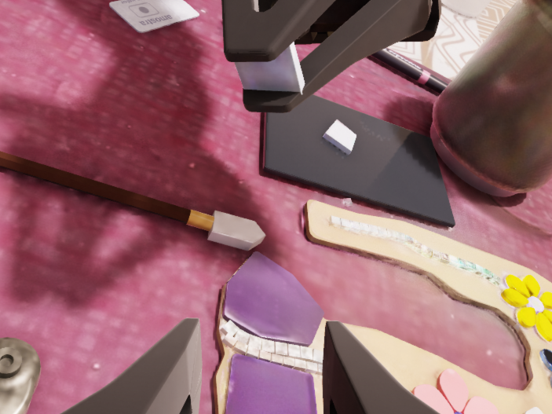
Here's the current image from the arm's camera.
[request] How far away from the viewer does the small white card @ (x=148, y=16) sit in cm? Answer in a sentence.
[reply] The distance from the camera to the small white card @ (x=148, y=16) is 36.3 cm.
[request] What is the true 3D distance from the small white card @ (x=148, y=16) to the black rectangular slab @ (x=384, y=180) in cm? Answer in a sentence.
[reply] Measured in 3D, the distance from the small white card @ (x=148, y=16) to the black rectangular slab @ (x=384, y=180) is 17.4 cm.
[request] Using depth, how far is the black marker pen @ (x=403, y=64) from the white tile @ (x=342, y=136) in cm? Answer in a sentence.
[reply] As the crow flies, the black marker pen @ (x=403, y=64) to the white tile @ (x=342, y=136) is 12.9 cm.
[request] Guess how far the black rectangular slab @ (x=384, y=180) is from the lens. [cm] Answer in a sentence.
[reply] The distance between the camera and the black rectangular slab @ (x=384, y=180) comes out to 34.9 cm.
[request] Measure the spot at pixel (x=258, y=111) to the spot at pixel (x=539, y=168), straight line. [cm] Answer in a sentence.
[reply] distance from the spot at pixel (x=258, y=111) to the spot at pixel (x=539, y=168) is roughly 25.9 cm
